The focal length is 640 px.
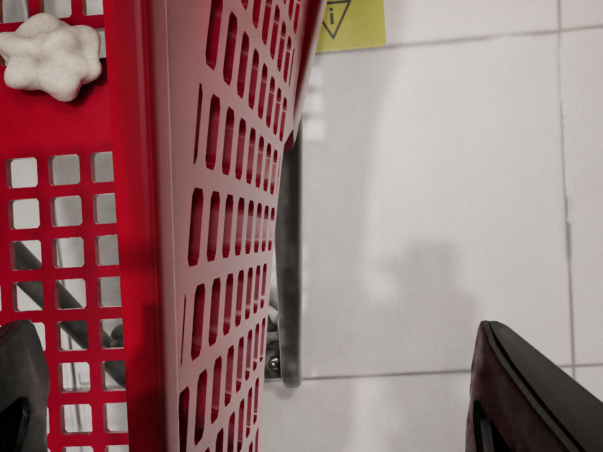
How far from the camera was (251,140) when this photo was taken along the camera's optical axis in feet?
0.915

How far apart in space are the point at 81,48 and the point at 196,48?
228 mm

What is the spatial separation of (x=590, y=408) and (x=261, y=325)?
291mm

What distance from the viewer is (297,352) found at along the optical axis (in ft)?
2.073

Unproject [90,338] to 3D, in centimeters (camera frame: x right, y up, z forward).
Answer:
(-12.7, -6.8, 39.3)

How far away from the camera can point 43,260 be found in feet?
1.304

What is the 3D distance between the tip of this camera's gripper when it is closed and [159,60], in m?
0.071

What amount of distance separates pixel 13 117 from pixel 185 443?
0.281 meters

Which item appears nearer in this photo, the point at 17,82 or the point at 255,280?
the point at 255,280

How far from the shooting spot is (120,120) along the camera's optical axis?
0.139 m

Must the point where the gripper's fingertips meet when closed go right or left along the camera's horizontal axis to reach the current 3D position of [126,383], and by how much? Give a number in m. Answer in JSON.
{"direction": "left", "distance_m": 0.035}

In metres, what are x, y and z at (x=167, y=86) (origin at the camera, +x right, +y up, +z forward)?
(-0.030, 0.032, 0.147)

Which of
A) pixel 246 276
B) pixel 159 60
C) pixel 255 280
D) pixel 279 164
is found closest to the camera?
pixel 159 60

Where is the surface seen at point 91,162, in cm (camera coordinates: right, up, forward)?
(-12.8, 3.9, 39.6)

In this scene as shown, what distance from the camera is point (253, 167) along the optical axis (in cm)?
28.0

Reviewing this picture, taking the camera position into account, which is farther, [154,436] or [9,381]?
[154,436]

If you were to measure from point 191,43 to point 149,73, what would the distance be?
41 mm

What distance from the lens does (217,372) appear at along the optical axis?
0.799ft

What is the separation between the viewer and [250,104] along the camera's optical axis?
0.880ft

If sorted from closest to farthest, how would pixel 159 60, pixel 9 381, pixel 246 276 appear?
pixel 9 381
pixel 159 60
pixel 246 276

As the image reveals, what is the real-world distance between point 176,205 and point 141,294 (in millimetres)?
29

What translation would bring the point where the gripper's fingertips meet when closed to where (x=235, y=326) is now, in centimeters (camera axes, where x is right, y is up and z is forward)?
(-1.9, -2.1, 16.5)

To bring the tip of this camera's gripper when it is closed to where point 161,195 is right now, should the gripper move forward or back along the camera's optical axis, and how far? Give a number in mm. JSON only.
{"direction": "forward", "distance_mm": 45}

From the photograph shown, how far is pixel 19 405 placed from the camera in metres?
0.100

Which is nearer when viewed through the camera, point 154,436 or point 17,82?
point 154,436

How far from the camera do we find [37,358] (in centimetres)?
10.5
